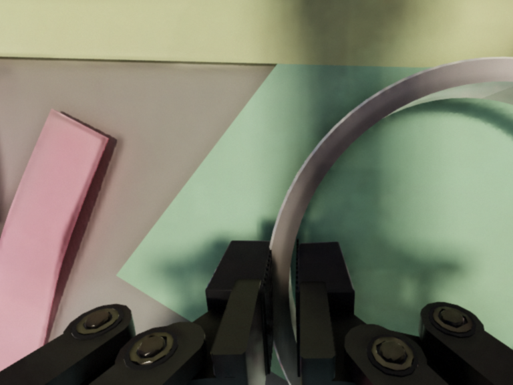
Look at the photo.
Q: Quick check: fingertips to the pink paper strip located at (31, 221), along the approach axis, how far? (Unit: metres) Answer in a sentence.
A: The forward offset of the pink paper strip located at (31, 221) from the gripper's fingertips along the gripper's axis is 0.016 metres.
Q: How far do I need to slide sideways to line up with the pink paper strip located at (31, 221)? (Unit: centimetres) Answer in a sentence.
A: The left-right offset of the pink paper strip located at (31, 221) with respect to the end effector is 7.3 centimetres to the left.
